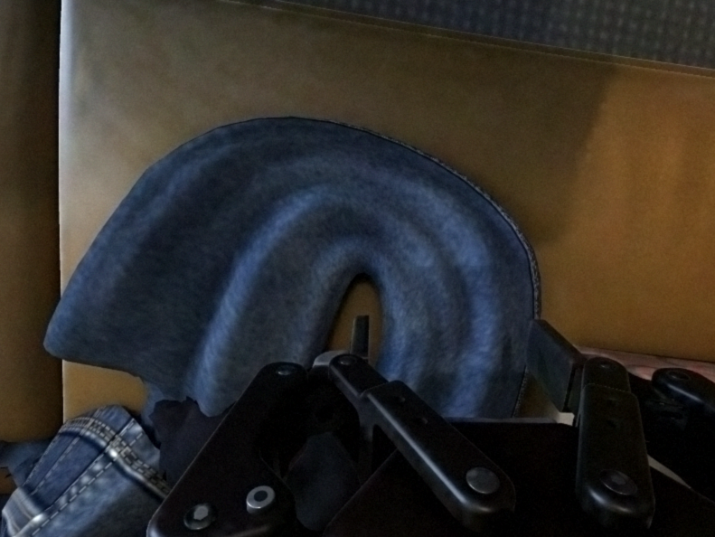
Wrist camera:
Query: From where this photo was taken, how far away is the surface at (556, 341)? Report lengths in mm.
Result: 130 millimeters
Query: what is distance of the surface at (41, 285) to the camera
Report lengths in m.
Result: 0.273 meters
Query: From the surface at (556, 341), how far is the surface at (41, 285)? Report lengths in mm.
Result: 328 millimeters
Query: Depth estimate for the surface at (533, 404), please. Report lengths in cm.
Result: 22.1 centimeters
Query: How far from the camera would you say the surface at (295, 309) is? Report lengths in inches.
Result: 7.9 inches
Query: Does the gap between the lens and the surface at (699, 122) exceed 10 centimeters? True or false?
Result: true
